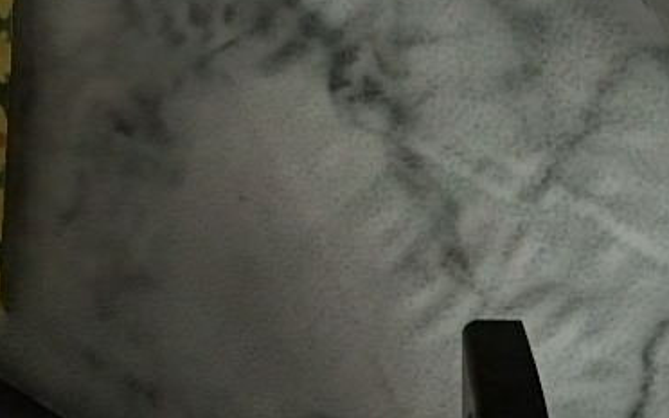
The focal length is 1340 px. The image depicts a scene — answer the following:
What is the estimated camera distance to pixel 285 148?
0.336 m

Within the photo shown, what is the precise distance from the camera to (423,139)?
0.335 meters

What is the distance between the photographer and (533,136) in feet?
1.095

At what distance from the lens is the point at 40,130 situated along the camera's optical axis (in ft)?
1.098

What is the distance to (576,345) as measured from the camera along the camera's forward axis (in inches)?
14.17

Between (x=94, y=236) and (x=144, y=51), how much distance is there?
5.3 cm

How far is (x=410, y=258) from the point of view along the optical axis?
0.349m

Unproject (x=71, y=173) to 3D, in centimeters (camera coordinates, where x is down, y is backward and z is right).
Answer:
(-0.9, -34.0, -6.7)

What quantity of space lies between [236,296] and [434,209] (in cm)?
5.7

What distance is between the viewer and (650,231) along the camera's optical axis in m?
0.345

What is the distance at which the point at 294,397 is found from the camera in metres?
0.368

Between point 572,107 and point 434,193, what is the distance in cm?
4.0

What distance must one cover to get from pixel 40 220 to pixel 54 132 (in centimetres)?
2.5

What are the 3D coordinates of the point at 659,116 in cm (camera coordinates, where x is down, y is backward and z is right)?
(-2.3, -33.1, 8.0)

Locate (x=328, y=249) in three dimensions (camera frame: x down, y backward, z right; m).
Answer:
(0.011, -0.348, -0.002)

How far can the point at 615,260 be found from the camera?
349 millimetres
